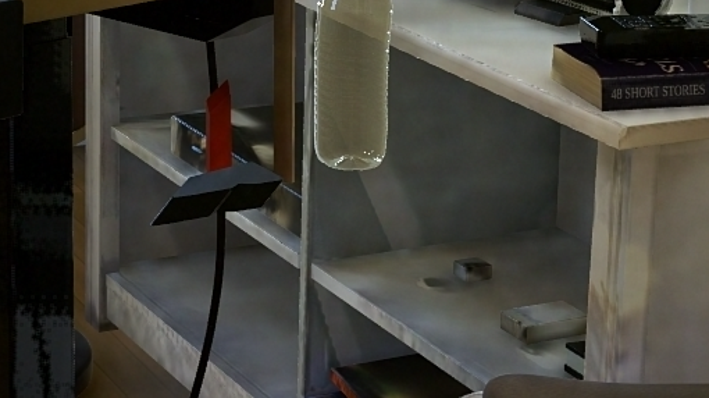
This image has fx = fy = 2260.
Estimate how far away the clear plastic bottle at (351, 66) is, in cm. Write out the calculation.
Physical size ≈ 6.2 cm
Edge pixels: (314, 64), (387, 68)
Apparent size = sqrt((387 - 314)^2 + (68 - 64)^2) = 73 px
Distance = focal length * physical size / apparent size = 2260 * 6.2 / 73 = 191.9 cm
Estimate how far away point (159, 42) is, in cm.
279.1
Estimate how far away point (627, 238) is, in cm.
175.4
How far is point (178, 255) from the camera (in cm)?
287.7
